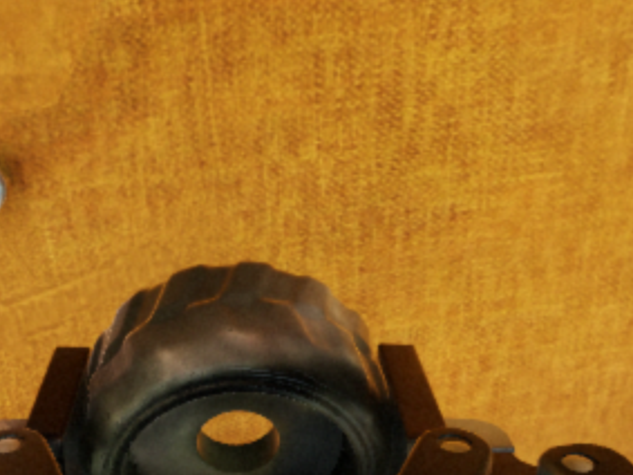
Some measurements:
Check whether the distance from the camera to pixel (72, 153) is below 0.6 metres. yes
What distance separates pixel (260, 110) from the camera? It's roughly 0.264 metres from the lens.
Check whether the distance from the camera to pixel (428, 57) exceeds 0.5 metres. no
What's the depth to pixel (115, 211)? 0.274 metres, roughly.
Checking: how far is pixel (412, 36) from my camera right now? Looks like 0.259 metres.
